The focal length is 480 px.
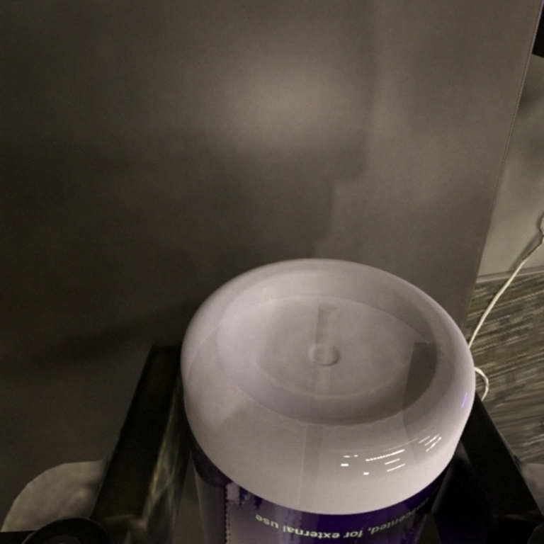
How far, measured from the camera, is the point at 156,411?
0.251 ft

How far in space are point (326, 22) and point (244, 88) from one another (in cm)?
2.2

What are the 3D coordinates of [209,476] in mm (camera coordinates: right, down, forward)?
(-10, 32, 75)

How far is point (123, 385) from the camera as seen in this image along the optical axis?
15.1 cm

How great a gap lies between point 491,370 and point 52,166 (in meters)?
1.730

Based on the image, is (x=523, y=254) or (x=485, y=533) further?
(x=523, y=254)

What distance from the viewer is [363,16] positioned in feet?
0.332

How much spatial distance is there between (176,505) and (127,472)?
21 mm

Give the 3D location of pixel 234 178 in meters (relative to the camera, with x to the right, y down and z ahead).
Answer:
(-0.009, -0.023, 0.117)

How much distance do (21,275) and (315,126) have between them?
0.270ft

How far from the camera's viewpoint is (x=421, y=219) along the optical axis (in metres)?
0.134

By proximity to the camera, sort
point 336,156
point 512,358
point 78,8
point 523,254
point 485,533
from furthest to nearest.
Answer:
point 512,358 > point 523,254 > point 336,156 > point 78,8 > point 485,533

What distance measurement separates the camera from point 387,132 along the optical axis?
117 millimetres

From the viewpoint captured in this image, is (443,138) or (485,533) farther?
(443,138)

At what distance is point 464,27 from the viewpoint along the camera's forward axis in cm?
10.6

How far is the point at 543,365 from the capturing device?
164.8cm

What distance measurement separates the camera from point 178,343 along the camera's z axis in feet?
0.300
